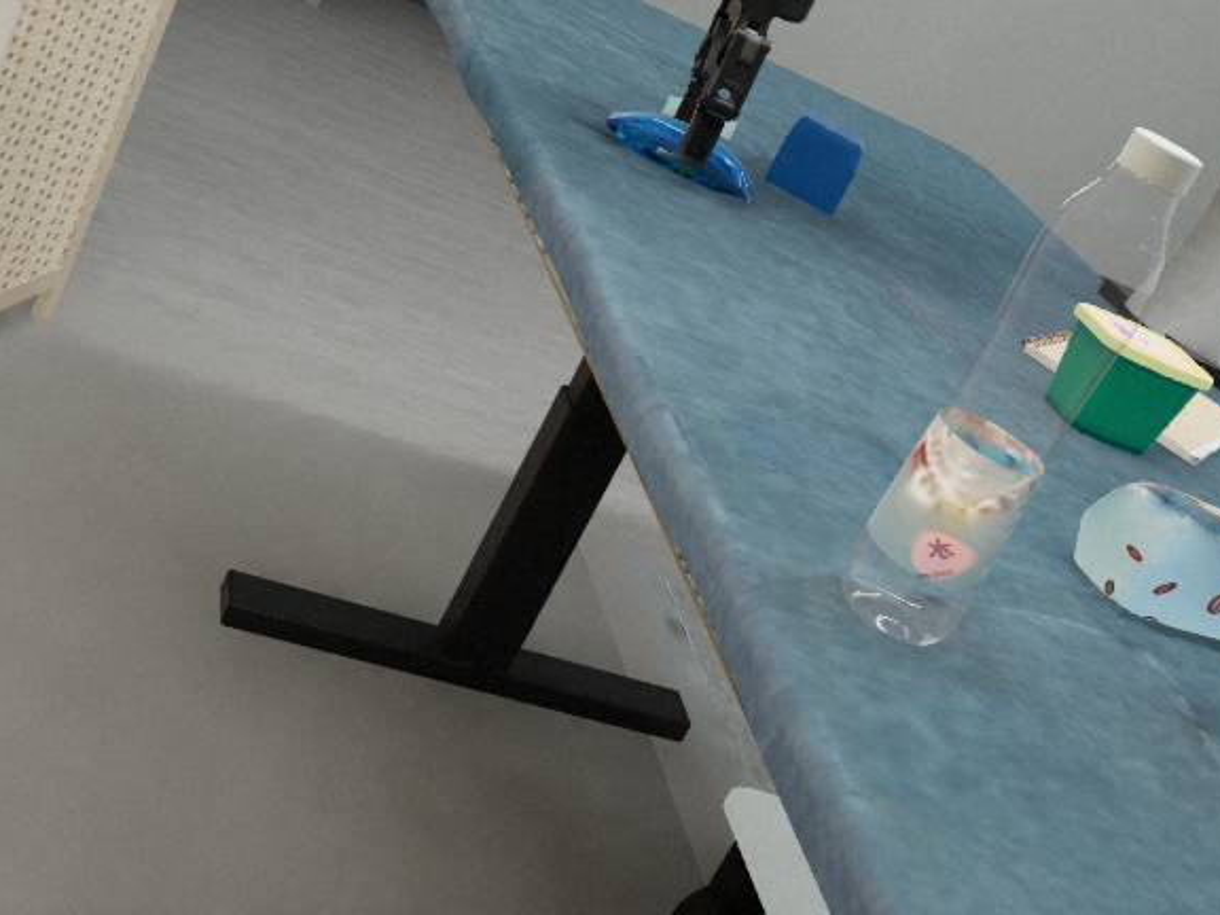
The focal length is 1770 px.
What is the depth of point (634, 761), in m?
2.021
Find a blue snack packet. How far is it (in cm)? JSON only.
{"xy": [657, 132], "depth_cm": 126.4}
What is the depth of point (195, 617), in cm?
184.3
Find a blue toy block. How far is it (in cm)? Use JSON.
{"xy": [824, 149], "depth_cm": 139.1}
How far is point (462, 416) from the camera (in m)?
2.601
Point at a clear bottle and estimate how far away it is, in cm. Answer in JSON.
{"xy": [975, 437], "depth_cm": 72.0}
